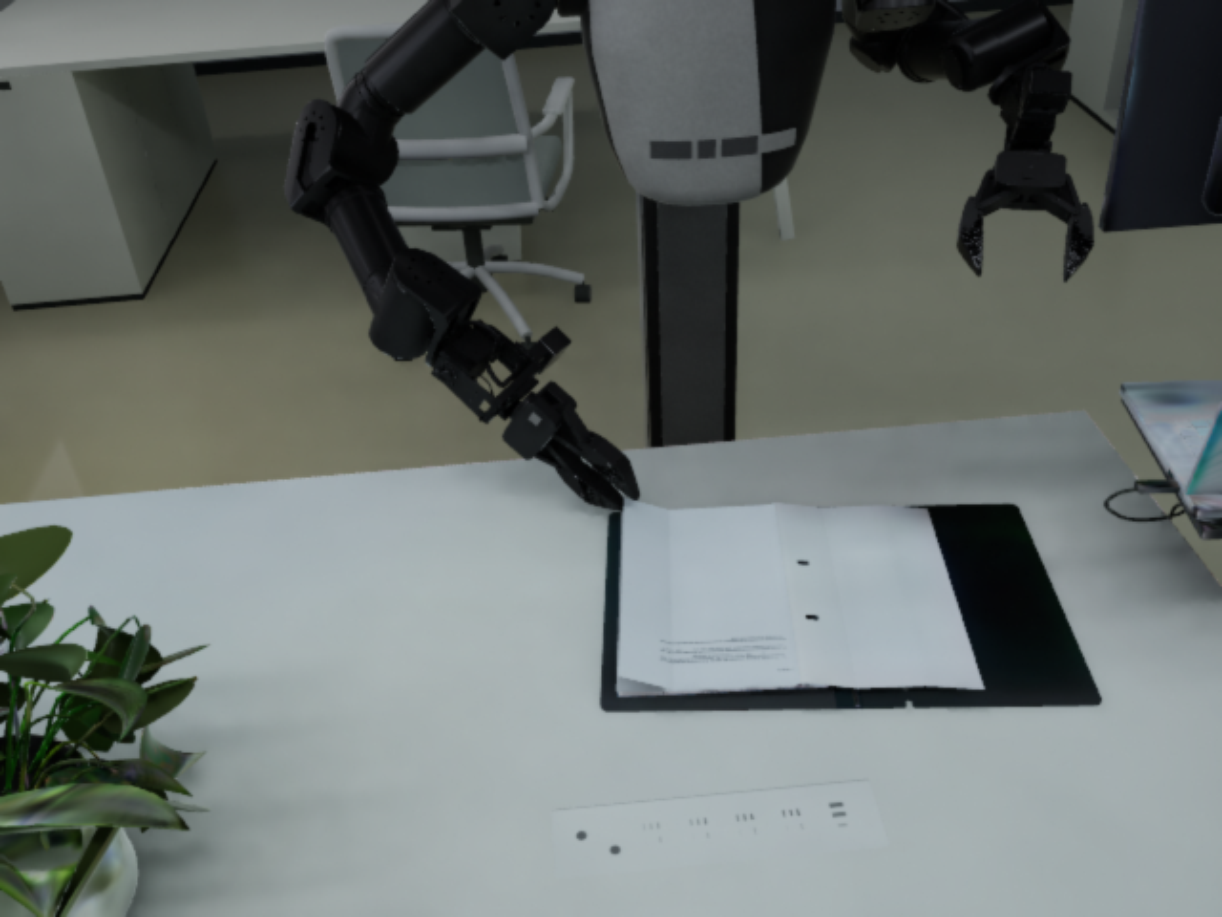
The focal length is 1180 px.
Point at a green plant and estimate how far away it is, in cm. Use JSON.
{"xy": [48, 854], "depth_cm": 85.0}
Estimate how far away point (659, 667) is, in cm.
121.1
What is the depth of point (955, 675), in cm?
119.5
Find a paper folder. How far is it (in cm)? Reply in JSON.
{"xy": [716, 625], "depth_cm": 126.3}
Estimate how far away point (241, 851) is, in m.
1.068
